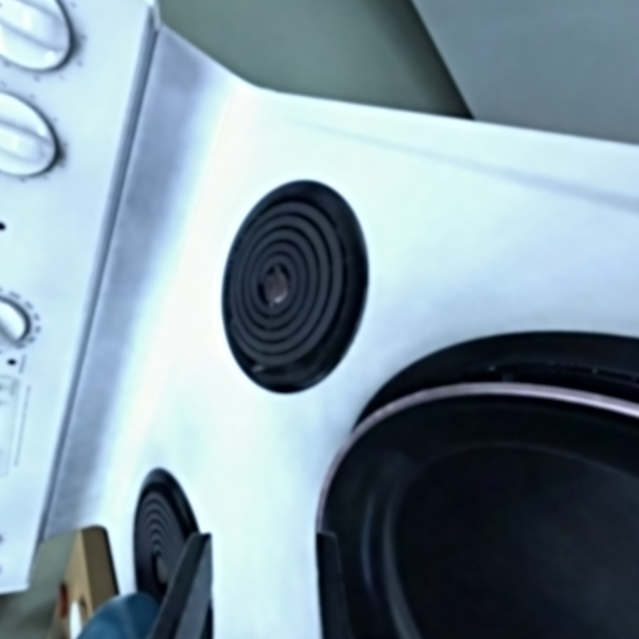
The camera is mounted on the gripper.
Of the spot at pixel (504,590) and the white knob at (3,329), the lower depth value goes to the spot at pixel (504,590).
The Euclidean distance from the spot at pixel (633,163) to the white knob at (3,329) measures 435mm.
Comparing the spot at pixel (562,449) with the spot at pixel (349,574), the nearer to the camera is the spot at pixel (562,449).
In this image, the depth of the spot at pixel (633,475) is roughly 120mm.
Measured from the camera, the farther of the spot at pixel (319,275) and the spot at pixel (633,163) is the spot at pixel (319,275).
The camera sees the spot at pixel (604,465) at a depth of 125mm.
